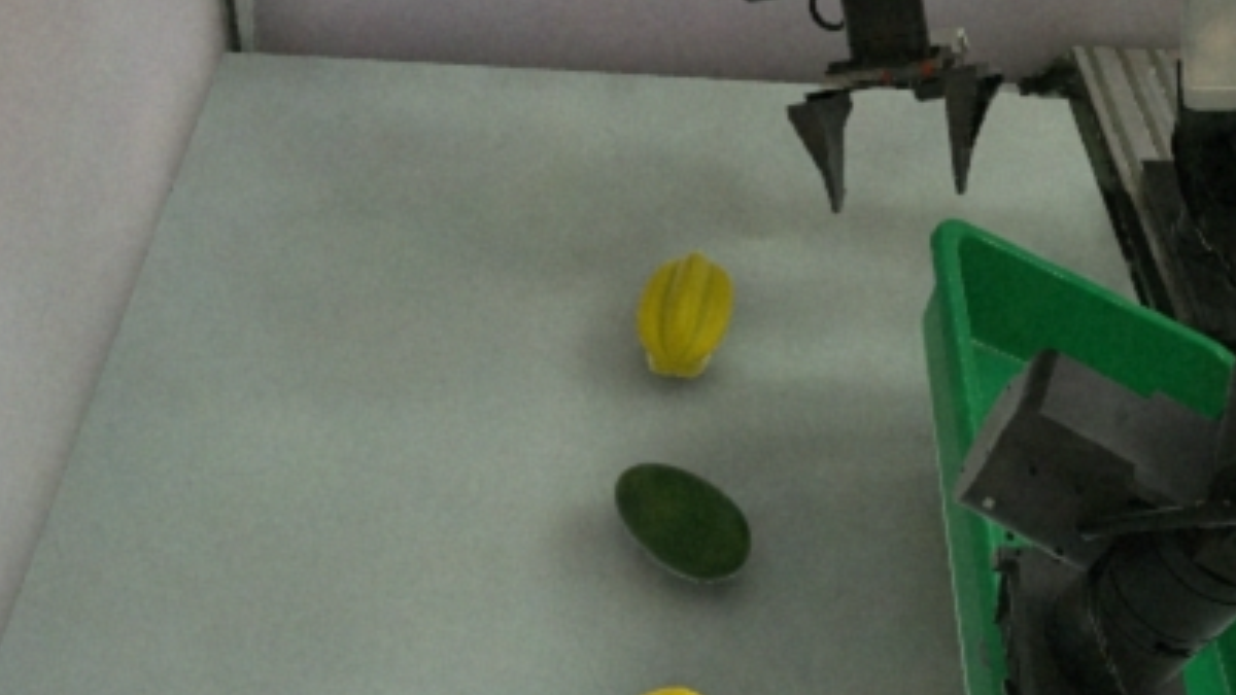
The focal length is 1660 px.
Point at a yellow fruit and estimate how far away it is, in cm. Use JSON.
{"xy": [687, 307], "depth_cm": 111.0}
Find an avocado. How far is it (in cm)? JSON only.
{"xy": [672, 529], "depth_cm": 97.0}
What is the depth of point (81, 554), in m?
0.97
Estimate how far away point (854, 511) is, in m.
1.05
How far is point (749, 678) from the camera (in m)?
0.95
